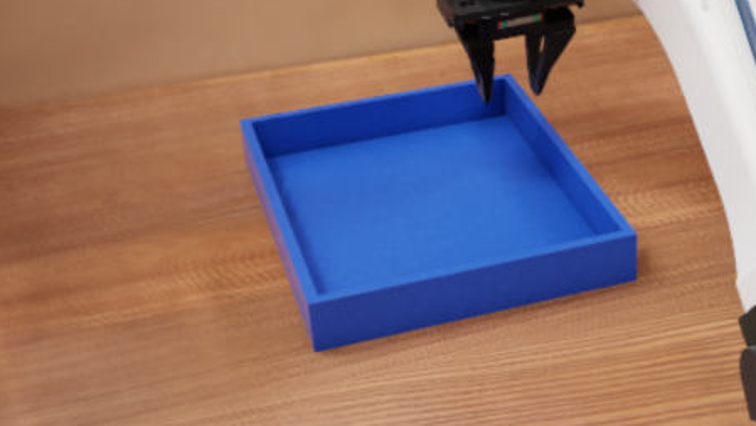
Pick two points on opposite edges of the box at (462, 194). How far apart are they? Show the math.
Real size ≈ 23.6 cm
Endpoints: (273, 237), (583, 167)
Size in pixels = √((583 - 273)² + (237 - 167)²) = 318 px
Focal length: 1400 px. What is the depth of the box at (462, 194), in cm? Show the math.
Depth = focal length × real size / size in pixels = 1400 × 23.6 / 318 = 103.9 cm
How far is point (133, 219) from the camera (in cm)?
107.7
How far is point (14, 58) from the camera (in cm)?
122.4
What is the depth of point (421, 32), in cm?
133.7
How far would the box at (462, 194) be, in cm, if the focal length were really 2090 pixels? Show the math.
Depth = focal length × real size / size in pixels = 2090 × 23.6 / 318 = 155.1 cm
